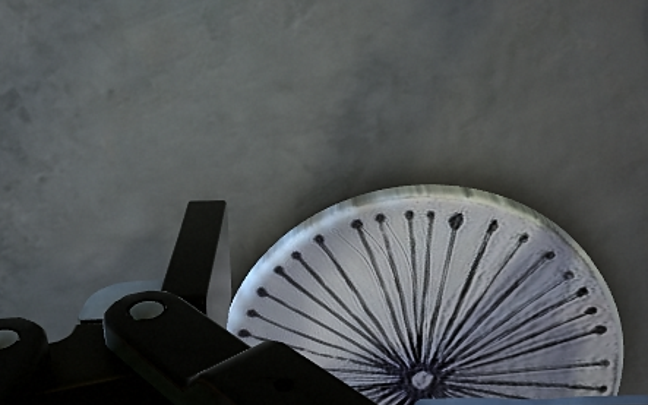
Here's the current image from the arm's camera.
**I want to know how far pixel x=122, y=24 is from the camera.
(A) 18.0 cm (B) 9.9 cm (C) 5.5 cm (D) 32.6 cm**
(A)

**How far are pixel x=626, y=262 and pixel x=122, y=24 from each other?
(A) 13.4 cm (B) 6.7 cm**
(A)

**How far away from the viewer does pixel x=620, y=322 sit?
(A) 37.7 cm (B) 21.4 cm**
(B)

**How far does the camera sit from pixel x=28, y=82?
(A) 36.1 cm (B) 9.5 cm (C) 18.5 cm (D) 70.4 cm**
(C)

